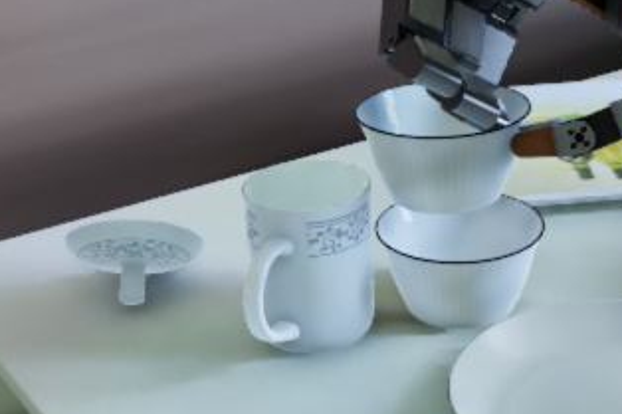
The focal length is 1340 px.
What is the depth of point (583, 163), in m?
1.12
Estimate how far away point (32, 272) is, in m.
0.96
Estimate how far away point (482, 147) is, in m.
0.81
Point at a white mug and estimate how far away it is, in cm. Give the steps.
Pixel: (302, 234)
Opposite edges: (306, 160), (309, 352)
Apparent size = √((309 − 306)² + (352 − 160)²) = 192 px
Real size ≈ 12.5 cm
Distance from the camera = focal length × real size ÷ apparent size = 1340 × 12.5 ÷ 192 = 87.2 cm
